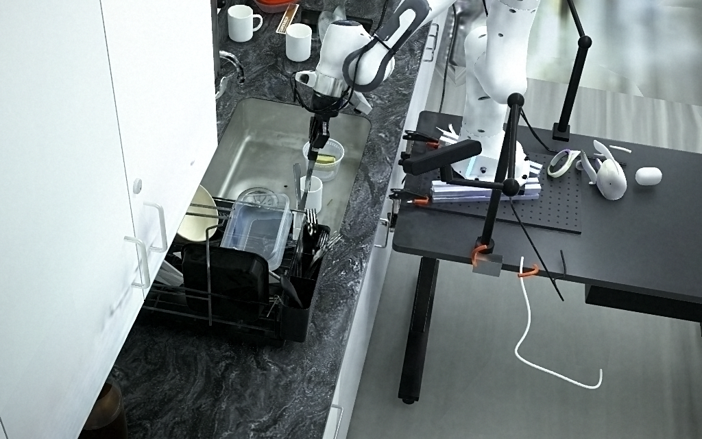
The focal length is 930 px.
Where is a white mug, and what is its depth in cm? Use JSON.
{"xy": [239, 14], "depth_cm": 286.0}
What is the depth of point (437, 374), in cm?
305.6
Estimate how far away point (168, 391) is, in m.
1.923
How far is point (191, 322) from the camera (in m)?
2.033
